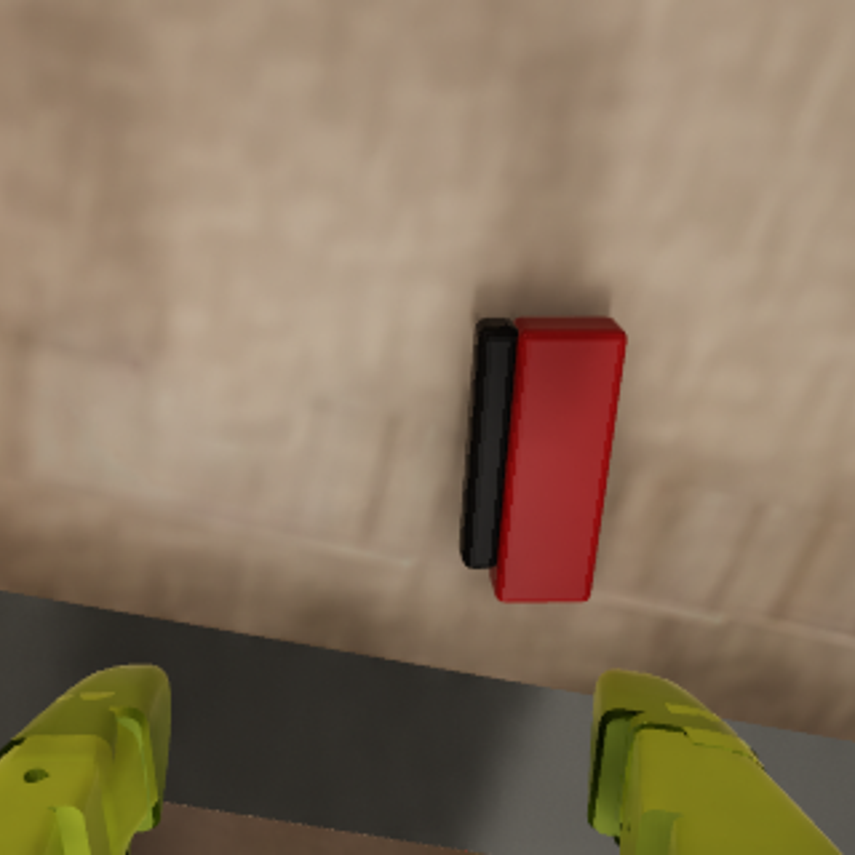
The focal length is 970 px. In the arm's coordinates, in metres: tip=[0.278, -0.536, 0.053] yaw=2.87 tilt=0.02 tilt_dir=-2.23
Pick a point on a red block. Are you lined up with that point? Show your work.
Red block: pixel (535, 474)
Spot straight below the gripper: (320, 492)
Error right in the image: about 0.023 m
Error up in the image: about 0.005 m
Image right, in the arm's axes = (cos(yaw), sin(yaw)) = (cos(2.87), sin(2.87)) = (-0.963, 0.268)
Image up, in the arm's axes = (-sin(yaw), cos(yaw)) = (-0.268, -0.963)
Move = error right * image right + error up * image up = 0.023 * (-0.963, 0.268) + 0.005 * (-0.268, -0.963) = (-0.023, 0.001) m
New position = tip + move = (0.278, -0.536) + (-0.023, 0.001) = (0.255, -0.535) m
Length of the move = sqrt((-0.023)^2 + 0.001^2) = 0.023 m
Lined up (within 0.02 m)? 0.023 >= 0.02, so no
